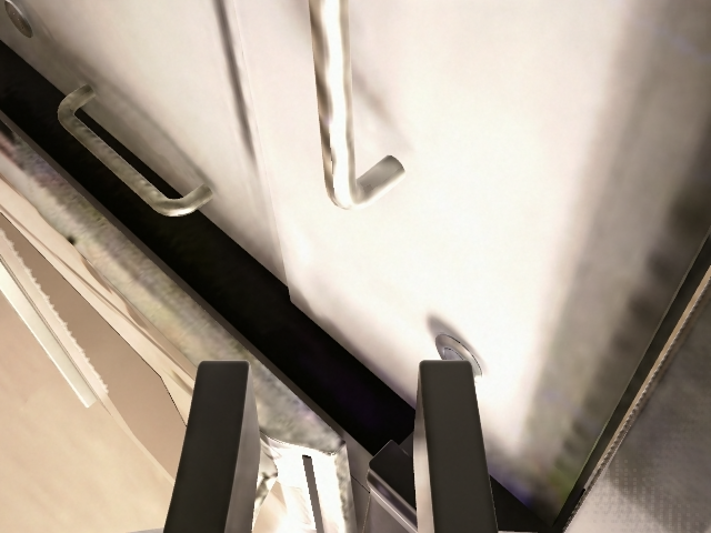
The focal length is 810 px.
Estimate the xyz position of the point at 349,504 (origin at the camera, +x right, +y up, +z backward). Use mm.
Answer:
(-3, -128, -436)

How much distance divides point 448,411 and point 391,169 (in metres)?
0.13

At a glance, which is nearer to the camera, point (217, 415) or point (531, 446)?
point (217, 415)

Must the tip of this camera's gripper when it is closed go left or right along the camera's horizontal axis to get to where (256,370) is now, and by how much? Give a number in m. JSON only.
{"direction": "left", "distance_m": 0.045}

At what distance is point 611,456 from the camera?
214 mm

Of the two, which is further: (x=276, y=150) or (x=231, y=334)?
(x=231, y=334)

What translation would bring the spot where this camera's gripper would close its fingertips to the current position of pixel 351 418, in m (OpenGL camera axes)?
(0.001, -0.050, -0.255)

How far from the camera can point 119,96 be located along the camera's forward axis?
418 millimetres

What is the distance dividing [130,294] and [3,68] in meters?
0.21

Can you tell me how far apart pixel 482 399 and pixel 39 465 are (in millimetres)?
1391

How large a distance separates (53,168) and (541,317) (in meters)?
0.35

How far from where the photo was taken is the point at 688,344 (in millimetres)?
162

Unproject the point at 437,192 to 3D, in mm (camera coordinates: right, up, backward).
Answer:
(24, 22, -241)

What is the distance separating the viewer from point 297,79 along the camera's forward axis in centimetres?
26.0

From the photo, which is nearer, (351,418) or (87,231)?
(351,418)

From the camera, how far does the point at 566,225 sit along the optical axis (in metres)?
0.20

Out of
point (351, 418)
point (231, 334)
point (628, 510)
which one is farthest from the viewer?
point (231, 334)

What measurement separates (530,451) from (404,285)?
0.08 metres

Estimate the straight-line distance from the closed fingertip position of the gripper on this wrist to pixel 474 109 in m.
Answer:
0.11

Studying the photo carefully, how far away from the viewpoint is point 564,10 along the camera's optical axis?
162mm

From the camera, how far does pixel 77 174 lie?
1.533ft

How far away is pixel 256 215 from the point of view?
14.94 inches

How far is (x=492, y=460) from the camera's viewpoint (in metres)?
0.34

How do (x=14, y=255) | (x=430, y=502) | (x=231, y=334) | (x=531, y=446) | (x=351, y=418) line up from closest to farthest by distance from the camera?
(x=430, y=502)
(x=531, y=446)
(x=351, y=418)
(x=231, y=334)
(x=14, y=255)

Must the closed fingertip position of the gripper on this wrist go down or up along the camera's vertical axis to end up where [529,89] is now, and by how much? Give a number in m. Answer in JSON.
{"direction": "up", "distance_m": 0.061}

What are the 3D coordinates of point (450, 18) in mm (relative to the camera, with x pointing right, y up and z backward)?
(22, 58, -189)
